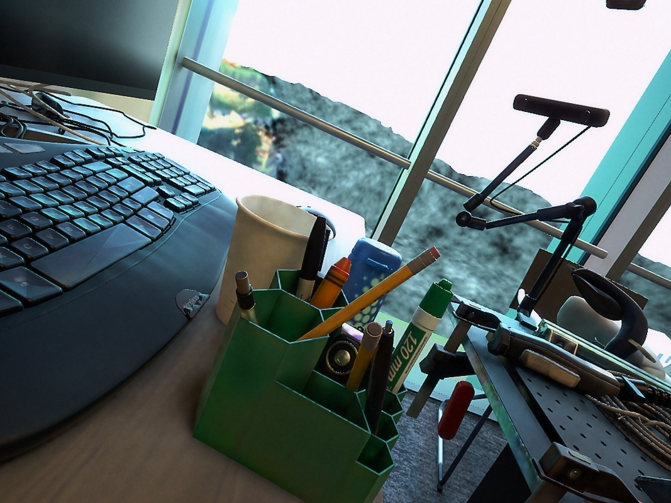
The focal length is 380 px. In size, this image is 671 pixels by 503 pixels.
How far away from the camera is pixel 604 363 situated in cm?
51.6

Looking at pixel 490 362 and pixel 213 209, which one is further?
pixel 213 209

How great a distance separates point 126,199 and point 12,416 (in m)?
0.252

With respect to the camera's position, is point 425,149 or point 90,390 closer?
point 90,390

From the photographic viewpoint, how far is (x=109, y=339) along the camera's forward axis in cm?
24.5

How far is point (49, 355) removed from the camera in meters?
0.215

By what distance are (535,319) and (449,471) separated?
57.3 cm

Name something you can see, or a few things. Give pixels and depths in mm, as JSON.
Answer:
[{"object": "pencil", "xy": [361, 362], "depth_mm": 193}]

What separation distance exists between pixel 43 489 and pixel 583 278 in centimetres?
74.4

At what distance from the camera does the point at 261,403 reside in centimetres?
21.4

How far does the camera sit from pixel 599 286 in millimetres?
646

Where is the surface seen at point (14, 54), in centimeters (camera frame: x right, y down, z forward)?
(-34.5, -21.3, 43.4)

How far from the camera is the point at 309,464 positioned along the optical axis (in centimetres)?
21.3

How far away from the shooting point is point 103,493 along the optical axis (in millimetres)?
188

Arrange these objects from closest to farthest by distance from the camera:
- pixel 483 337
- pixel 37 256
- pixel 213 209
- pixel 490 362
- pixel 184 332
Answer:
pixel 37 256, pixel 184 332, pixel 490 362, pixel 213 209, pixel 483 337

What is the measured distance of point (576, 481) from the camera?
0.269 meters

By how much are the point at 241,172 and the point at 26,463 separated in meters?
0.779

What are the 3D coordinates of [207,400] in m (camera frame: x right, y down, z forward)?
(-0.073, 0.086, 0.223)
